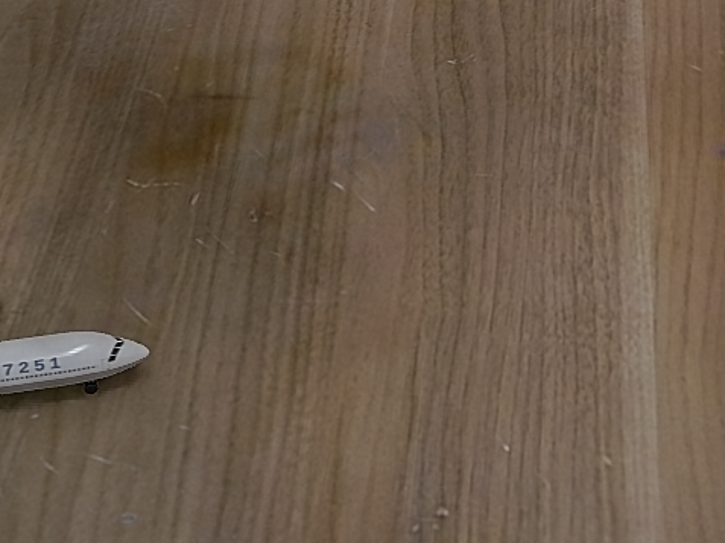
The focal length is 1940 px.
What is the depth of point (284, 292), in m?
0.68
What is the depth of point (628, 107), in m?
0.77
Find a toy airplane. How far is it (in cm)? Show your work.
Position in the image: (70, 358)
Endpoints: (74, 331), (74, 383)
Size in pixels = 383 - 331 = 52 px
Physical size ≈ 1.6 cm
Depth = focal length * physical size / size in pixels = 1940 * 1.6 / 52 = 59.7 cm
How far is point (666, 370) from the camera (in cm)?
64.7
